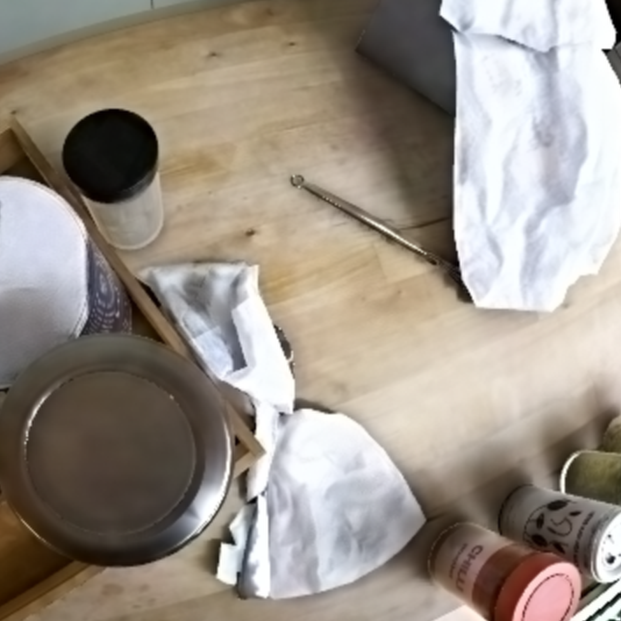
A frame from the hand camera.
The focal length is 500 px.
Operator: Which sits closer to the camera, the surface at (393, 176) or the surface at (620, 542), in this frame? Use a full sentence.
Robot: Looking at the surface at (393, 176) and the surface at (620, 542), what sits nearer the lens is the surface at (620, 542).
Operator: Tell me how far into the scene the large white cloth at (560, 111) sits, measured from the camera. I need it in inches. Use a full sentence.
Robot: The camera sees the large white cloth at (560, 111) at a depth of 11.8in.
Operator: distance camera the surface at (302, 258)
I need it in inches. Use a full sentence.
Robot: The picture puts the surface at (302, 258) at a depth of 13.8in.
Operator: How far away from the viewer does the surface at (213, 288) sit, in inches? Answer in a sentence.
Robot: The distance between the camera and the surface at (213, 288) comes out to 12.4in.
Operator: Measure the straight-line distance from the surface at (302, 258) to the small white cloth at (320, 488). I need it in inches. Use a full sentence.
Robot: The actual distance between the surface at (302, 258) and the small white cloth at (320, 488) is close to 6.2in.
